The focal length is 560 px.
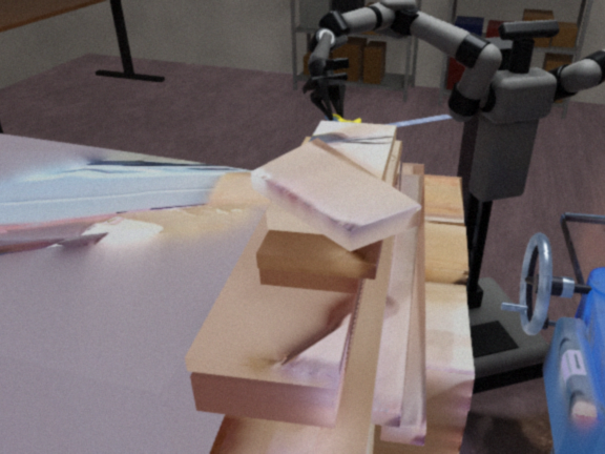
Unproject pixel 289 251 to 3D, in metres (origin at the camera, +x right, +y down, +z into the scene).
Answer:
(-0.020, 0.039, 0.879)

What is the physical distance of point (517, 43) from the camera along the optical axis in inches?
60.48

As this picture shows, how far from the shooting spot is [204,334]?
0.81 metres

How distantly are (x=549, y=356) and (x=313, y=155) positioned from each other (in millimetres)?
602

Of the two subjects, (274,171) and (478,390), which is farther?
(478,390)

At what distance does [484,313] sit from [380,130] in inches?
48.93

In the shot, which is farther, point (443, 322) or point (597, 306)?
point (597, 306)

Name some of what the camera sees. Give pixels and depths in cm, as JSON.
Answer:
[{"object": "wooden board", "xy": [368, 207], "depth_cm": 84.6}]

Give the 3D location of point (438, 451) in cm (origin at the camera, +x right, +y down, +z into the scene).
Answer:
(23.4, 38.6, 94.7)

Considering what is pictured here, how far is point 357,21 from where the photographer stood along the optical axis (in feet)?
4.70

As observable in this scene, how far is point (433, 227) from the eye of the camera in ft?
3.88

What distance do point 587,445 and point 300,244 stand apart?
0.57 metres

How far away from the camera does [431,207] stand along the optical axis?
1.25 metres

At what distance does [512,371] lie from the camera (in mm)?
2015

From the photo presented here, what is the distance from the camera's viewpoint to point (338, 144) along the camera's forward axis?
44.59 inches

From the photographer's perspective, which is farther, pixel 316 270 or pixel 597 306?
pixel 597 306

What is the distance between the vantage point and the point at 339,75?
1.35 m

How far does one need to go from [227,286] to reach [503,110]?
105.1 cm
